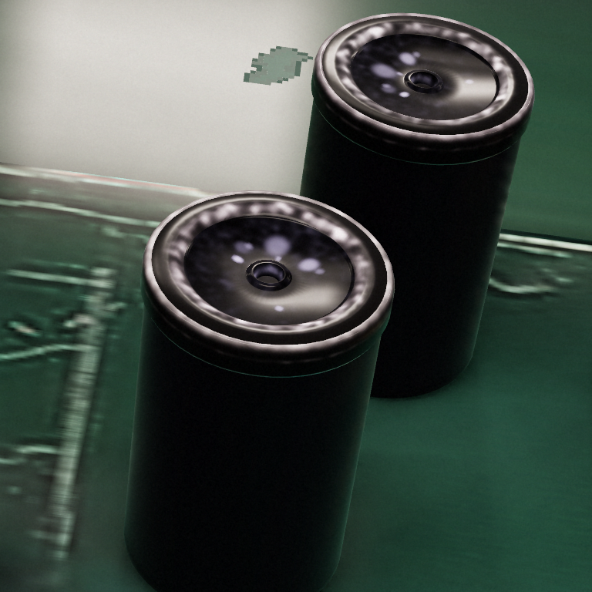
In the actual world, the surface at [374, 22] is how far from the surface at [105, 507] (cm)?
about 16 cm
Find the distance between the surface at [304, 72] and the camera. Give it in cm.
about 78 cm
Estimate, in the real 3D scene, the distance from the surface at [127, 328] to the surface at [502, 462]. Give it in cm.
about 12 cm
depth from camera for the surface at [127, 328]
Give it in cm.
about 66 cm
